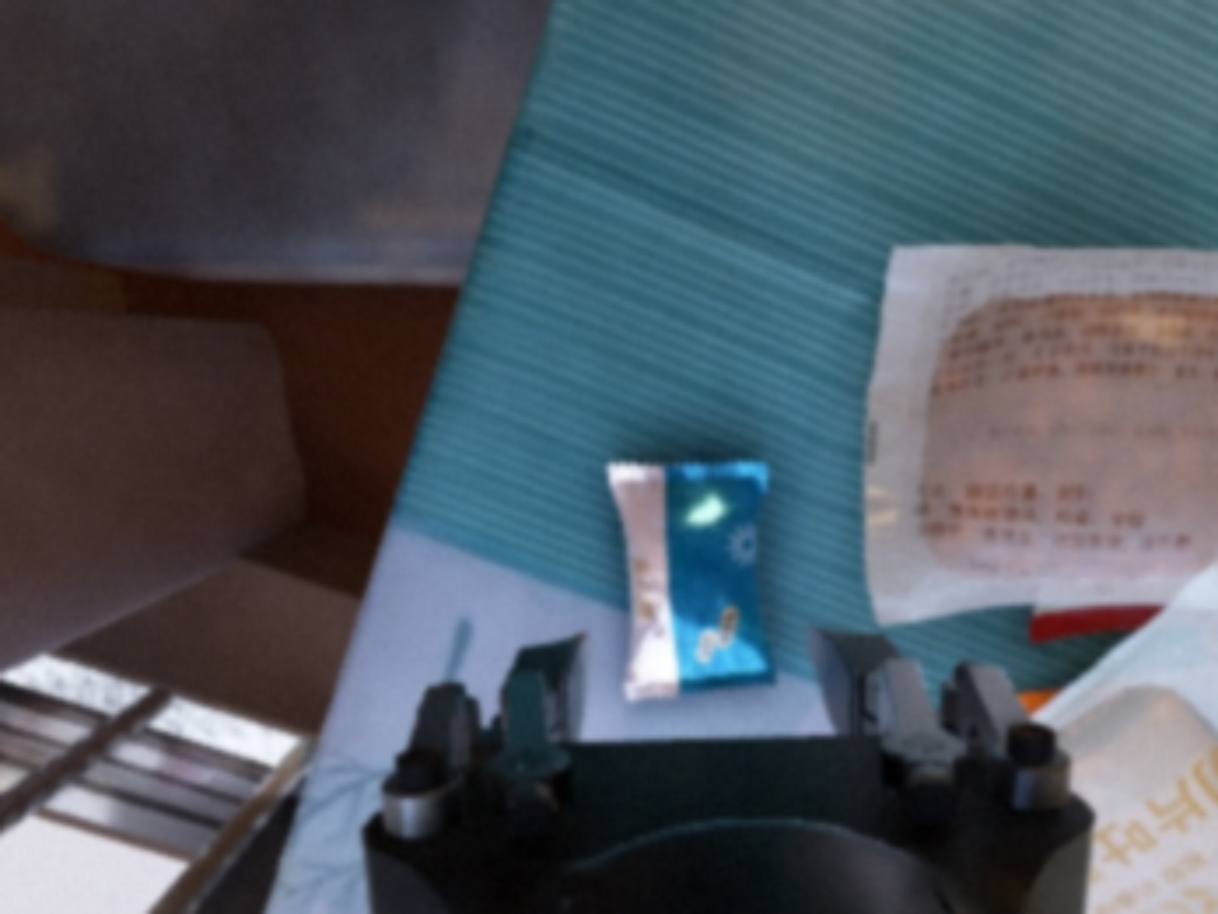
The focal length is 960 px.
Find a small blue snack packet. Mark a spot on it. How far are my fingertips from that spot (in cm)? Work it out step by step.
Where the fingertips would meet: pixel (699, 639), depth ≈ 23.7 cm
Small blue snack packet: pixel (691, 604), depth ≈ 27.3 cm
Forward = object depth − fingertip depth = 27.3 − 23.7 = 3.6 cm
Right of the fingertips ≈ -0.2 cm
Down from the fingertips ≈ -0.8 cm
Total distance = √(forward² + right² + down²) = √(3.6² + (-0.2)² + (-0.8)²) = 3.7 cm
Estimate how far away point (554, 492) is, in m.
0.28
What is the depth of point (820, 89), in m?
0.26
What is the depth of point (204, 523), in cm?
71.8
